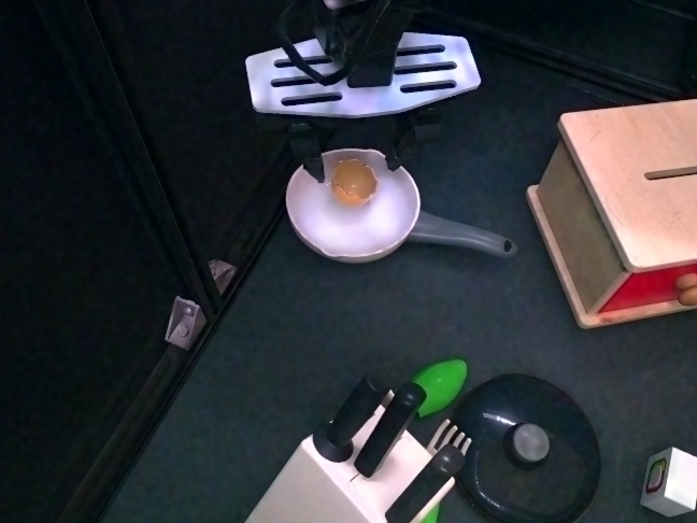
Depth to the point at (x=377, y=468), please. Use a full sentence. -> In camera coordinates, the point at (x=377, y=468) has a depth of 0.302 m.
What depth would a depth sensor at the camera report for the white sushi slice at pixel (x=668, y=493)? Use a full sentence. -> Along the camera's viewing axis, the white sushi slice at pixel (x=668, y=493) is 0.388 m out.
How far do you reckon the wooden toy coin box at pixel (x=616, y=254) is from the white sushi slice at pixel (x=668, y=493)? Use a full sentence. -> The real-world distance between the wooden toy coin box at pixel (x=616, y=254) and the white sushi slice at pixel (x=668, y=493) is approximately 0.169 m.
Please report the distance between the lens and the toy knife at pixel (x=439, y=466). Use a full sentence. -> Looking through the camera, the toy knife at pixel (x=439, y=466) is about 0.263 m away.
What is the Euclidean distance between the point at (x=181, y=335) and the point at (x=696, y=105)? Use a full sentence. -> A straight line from the point at (x=181, y=335) to the point at (x=696, y=105) would be 0.462 m long.
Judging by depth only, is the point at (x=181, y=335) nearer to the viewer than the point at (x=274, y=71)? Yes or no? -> no
